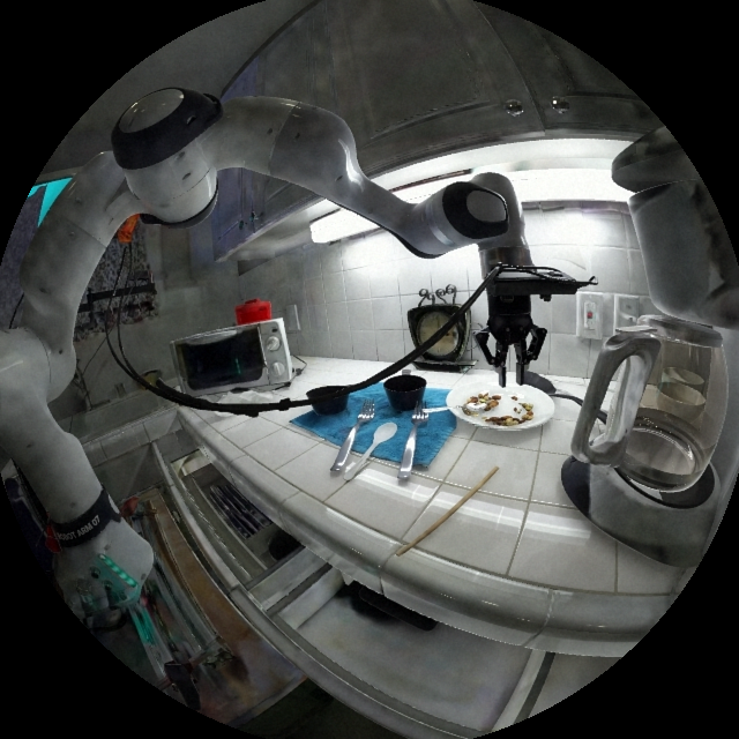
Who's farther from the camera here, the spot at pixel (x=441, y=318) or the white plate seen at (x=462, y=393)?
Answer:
The spot at pixel (x=441, y=318).
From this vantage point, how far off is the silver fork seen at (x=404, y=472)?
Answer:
Roughly 32.2 cm.
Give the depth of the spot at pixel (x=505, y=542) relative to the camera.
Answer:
Roughly 19.4 cm.
